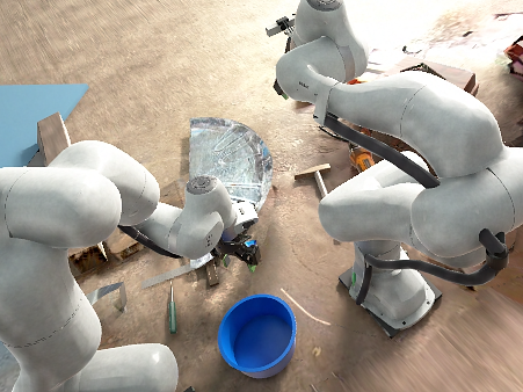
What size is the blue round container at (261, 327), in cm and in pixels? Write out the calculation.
Actual span ≈ 18.3 cm
Edge pixels: (257, 294), (257, 377)
Span in pixels = 377 - 294 = 83 px
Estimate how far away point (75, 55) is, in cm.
216.5
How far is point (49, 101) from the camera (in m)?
1.896
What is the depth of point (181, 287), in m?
1.258
